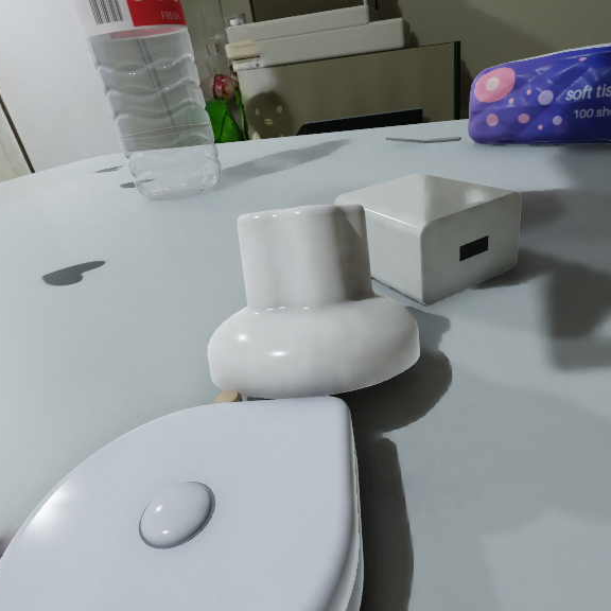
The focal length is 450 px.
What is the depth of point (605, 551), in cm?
6.9
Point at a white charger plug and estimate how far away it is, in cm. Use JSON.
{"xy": [460, 252], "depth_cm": 14.0}
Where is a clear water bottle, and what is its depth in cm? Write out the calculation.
Position in the image: (155, 150)
Opposite edges: (107, 103), (199, 81)
Size in pixels = √((199 - 107)² + (103 - 81)²) = 95 px
Physical size ≈ 6.1 cm
Distance from the camera = focal length × physical size / size in pixels = 450 × 6.1 / 95 = 28.9 cm
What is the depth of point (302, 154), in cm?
41.1
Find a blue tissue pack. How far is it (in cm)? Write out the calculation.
Position in the image: (507, 105)
Opposite edges: (567, 49), (582, 144)
Size in pixels = √((582 - 567)² + (144 - 49)²) = 96 px
Physical size ≈ 6.2 cm
Distance from the camera = focal length × physical size / size in pixels = 450 × 6.2 / 96 = 29.1 cm
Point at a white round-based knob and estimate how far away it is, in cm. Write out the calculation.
Position in the image: (308, 334)
Opposite edges: (303, 206), (317, 396)
Size in pixels = √((317 - 303)² + (396 - 206)²) = 191 px
Physical size ≈ 3.7 cm
Distance from the camera = focal length × physical size / size in pixels = 450 × 3.7 / 191 = 8.7 cm
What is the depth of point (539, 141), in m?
0.321
